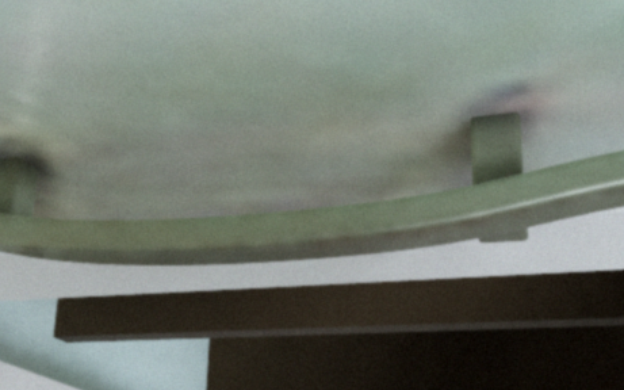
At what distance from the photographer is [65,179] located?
0.21 meters

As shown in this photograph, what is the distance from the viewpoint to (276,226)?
0.527ft

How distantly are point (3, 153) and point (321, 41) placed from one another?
8.1cm

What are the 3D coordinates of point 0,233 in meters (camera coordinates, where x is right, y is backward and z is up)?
(-0.061, -0.177, -0.008)

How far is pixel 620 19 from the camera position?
146 millimetres

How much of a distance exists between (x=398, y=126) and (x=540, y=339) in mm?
660

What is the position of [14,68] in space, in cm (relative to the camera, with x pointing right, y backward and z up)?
(-5.2, -16.0, 2.2)

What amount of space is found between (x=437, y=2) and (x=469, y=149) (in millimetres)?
54

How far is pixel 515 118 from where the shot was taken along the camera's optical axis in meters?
0.17

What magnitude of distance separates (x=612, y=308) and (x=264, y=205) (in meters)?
0.35

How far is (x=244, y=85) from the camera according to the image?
165 millimetres

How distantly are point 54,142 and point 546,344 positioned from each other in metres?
0.67

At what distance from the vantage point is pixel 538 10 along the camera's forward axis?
14.3 cm

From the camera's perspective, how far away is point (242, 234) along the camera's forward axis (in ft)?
0.53

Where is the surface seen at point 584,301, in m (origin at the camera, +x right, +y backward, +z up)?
(0.150, -0.528, -0.059)

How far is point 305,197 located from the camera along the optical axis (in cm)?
21.4

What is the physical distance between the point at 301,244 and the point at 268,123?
0.03m

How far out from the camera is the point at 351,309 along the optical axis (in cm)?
56.2
